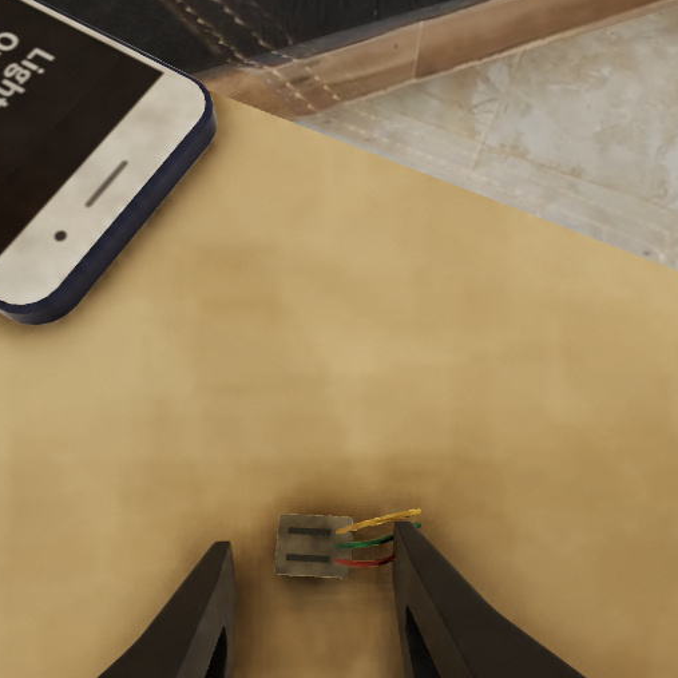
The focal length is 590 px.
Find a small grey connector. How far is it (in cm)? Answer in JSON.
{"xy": [328, 552], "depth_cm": 11.0}
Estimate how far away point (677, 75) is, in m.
0.693
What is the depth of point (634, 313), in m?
0.136
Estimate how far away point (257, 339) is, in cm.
13.4
